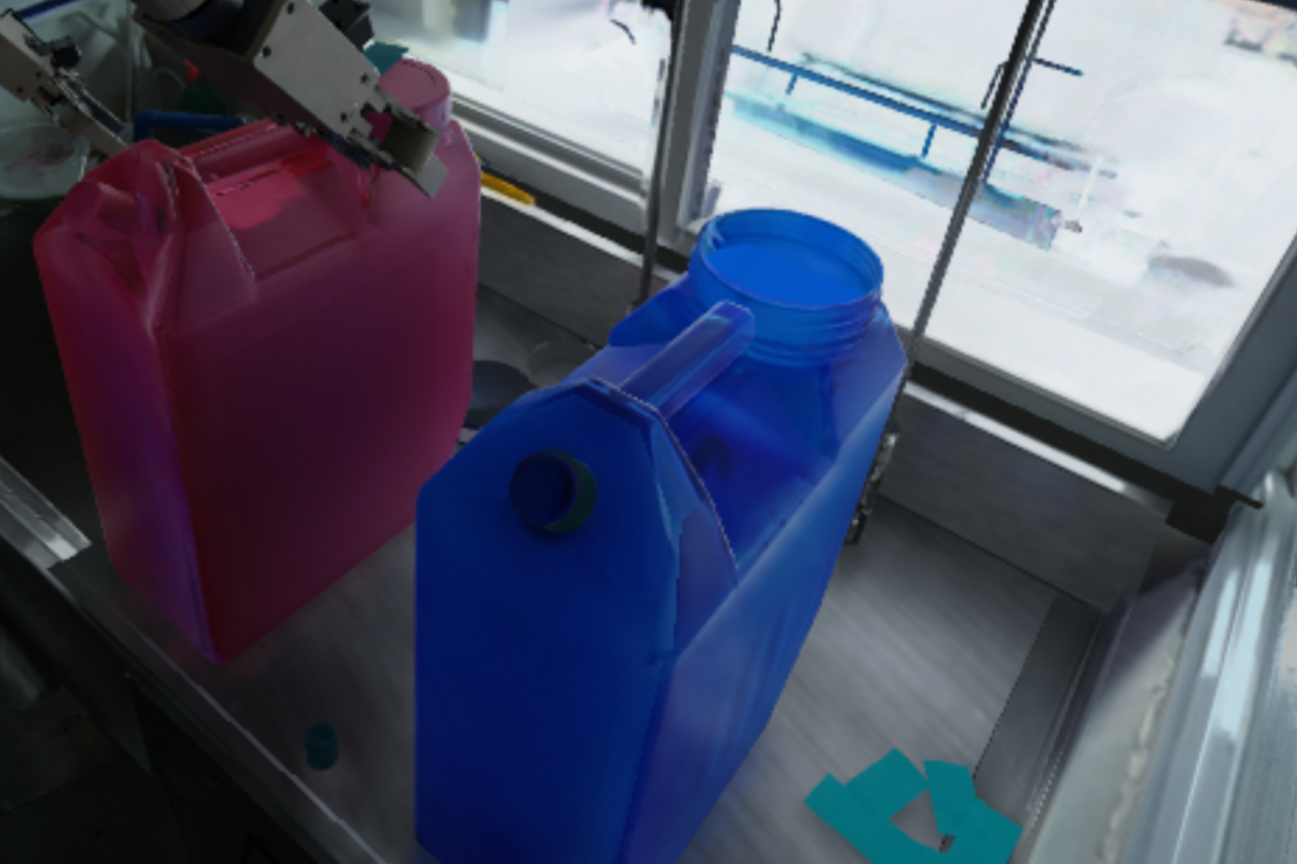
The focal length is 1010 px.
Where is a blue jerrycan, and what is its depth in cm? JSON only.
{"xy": [630, 610], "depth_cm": 46.4}
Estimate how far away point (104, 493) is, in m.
0.82
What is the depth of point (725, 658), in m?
0.55
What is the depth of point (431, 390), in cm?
89.1
